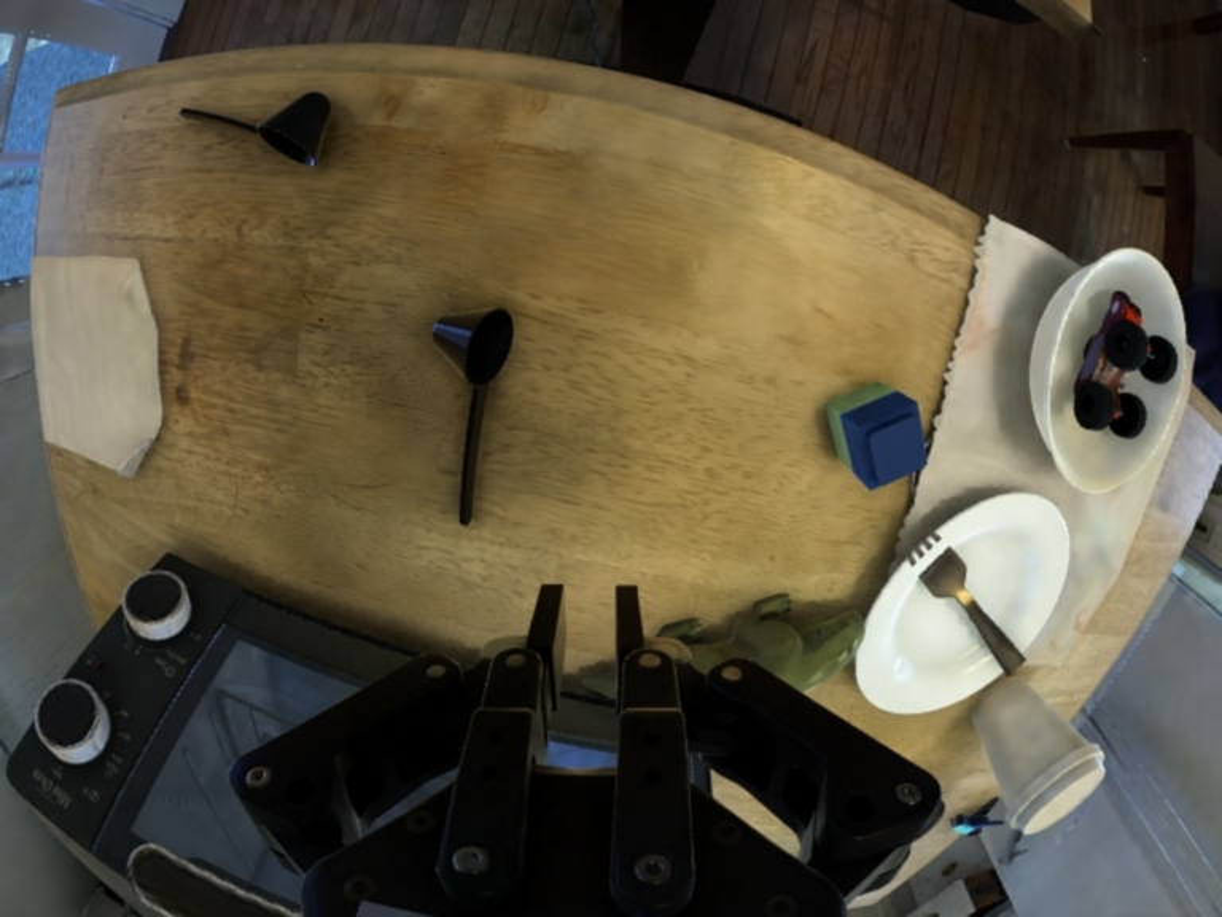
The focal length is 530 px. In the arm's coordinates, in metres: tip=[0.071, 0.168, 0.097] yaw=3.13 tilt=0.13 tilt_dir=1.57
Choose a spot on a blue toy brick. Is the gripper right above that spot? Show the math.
Blue toy brick: pixel (896, 422)
Where the gripper would land: (597, 476)
Gap right in the image ≈ 0.127 m
Gap up in the image ≈ 0.043 m
Image right, in the arm's axes = (cos(yaw), sin(yaw)) = (cos(3.13), sin(3.13)) = (-1.000, 0.012)
Image up, in the arm's axes = (-sin(yaw), cos(yaw)) = (-0.012, -1.000)
Move = gap right × image right + gap up × image up = 0.127 × (-1.000, 0.012) + 0.043 × (-0.012, -1.000) = (-0.128, -0.041) m
New position = tip + move = (0.071, 0.168) + (-0.128, -0.041) = (-0.057, 0.127) m
Length of the move = √((-0.128)² + (-0.041)²) = 0.134 m
Lined up (within 0.02 m)? 0.134 ≥ 0.02, so no
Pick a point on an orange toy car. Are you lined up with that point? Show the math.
Orange toy car: pixel (1127, 417)
Where the gripper would land: (597, 476)
Gap right in the image ≈ 0.312 m
Gap up in the image ≈ 0.050 m
Image right, in the arm's axes = (cos(yaw), sin(yaw)) = (cos(3.13), sin(3.13)) = (-1.000, 0.012)
Image up, in the arm's axes = (-sin(yaw), cos(yaw)) = (-0.012, -1.000)
Move = gap right × image right + gap up × image up = 0.312 × (-1.000, 0.012) + 0.050 × (-0.012, -1.000) = (-0.313, -0.046) m
New position = tip + move = (0.071, 0.168) + (-0.313, -0.046) = (-0.242, 0.122) m
Length of the move = √((-0.313)² + (-0.046)²) = 0.316 m
Lined up (within 0.02 m)? 0.316 ≥ 0.02, so no
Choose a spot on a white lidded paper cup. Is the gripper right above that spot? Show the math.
White lidded paper cup: pixel (1046, 736)
Where the gripper would land: (597, 476)
Gap right in the image ≈ 0.325 m
Gap up in the image ≈ -0.179 m
Image right, in the arm's axes = (cos(yaw), sin(yaw)) = (cos(3.13), sin(3.13)) = (-1.000, 0.012)
Image up, in the arm's axes = (-sin(yaw), cos(yaw)) = (-0.012, -1.000)
Move = gap right × image right + gap up × image up = 0.325 × (-1.000, 0.012) + (-0.179) × (-0.012, -1.000) = (-0.323, 0.183) m
New position = tip + move = (0.071, 0.168) + (-0.323, 0.183) = (-0.252, 0.351) m
Length of the move = √((-0.323)² + 0.183²) = 0.371 m
Lined up (within 0.02 m)? 0.371 ≥ 0.02, so no
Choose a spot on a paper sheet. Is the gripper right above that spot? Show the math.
Paper sheet: pixel (102, 327)
Where the gripper would land: (597, 476)
Gap right in the image ≈ -0.314 m
Gap up in the image ≈ 0.101 m
Image right, in the arm's axes = (cos(yaw), sin(yaw)) = (cos(3.13), sin(3.13)) = (-1.000, 0.012)
Image up, in the arm's axes = (-sin(yaw), cos(yaw)) = (-0.012, -1.000)
Move = gap right × image right + gap up × image up = -0.314 × (-1.000, 0.012) + 0.101 × (-0.012, -1.000) = (0.313, -0.105) m
New position = tip + move = (0.071, 0.168) + (0.313, -0.105) = (0.384, 0.063) m
Length of the move = √(0.313² + (-0.105)²) = 0.330 m
Lined up (within 0.02 m)? 0.330 ≥ 0.02, so no
